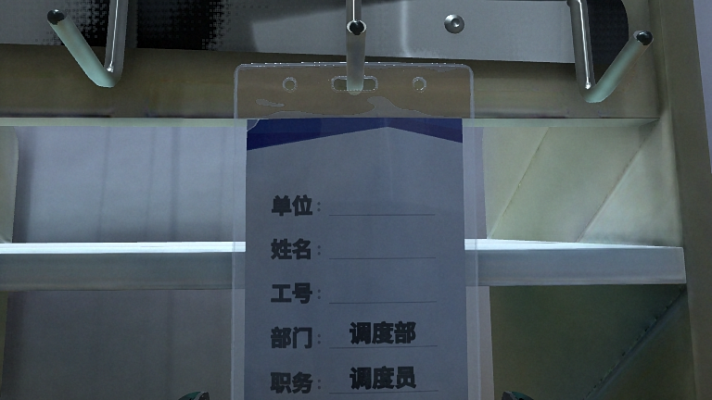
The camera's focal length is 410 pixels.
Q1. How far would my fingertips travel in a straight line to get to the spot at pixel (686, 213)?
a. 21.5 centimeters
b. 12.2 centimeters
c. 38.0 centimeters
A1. b

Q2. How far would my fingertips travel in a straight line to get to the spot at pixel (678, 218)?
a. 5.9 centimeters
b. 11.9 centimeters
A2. b

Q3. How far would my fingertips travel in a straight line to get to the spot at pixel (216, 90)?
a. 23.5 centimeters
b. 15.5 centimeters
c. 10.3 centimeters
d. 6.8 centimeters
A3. c

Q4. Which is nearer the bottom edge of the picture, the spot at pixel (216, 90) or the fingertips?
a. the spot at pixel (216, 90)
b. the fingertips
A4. b

